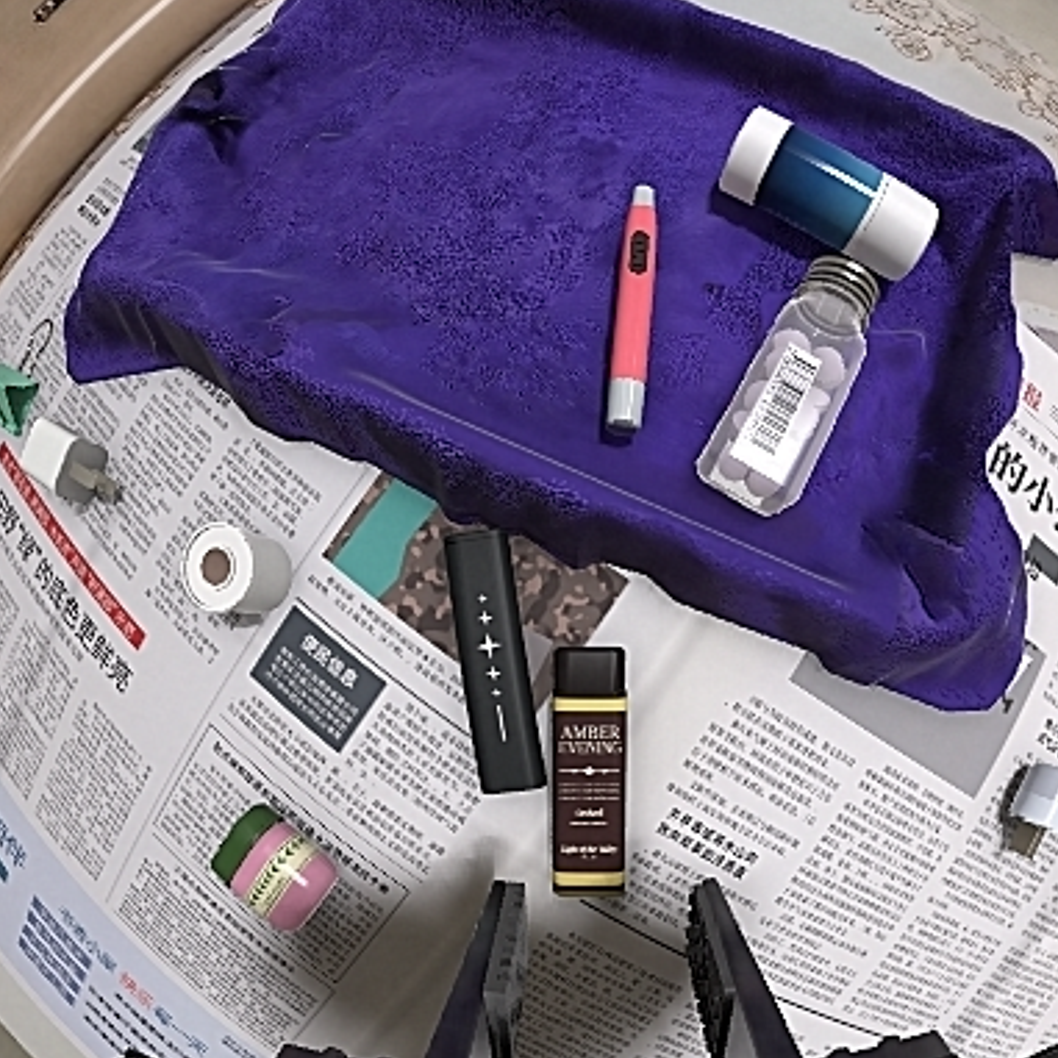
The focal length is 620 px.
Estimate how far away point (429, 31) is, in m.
0.23
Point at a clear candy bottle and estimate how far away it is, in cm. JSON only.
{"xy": [798, 395], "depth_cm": 17.0}
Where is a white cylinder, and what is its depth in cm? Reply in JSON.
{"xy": [237, 556], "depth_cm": 16.9}
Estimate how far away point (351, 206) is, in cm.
21.9
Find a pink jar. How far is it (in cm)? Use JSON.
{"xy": [273, 873], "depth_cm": 15.3}
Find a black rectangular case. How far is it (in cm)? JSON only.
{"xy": [509, 695], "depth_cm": 17.8}
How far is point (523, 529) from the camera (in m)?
0.19
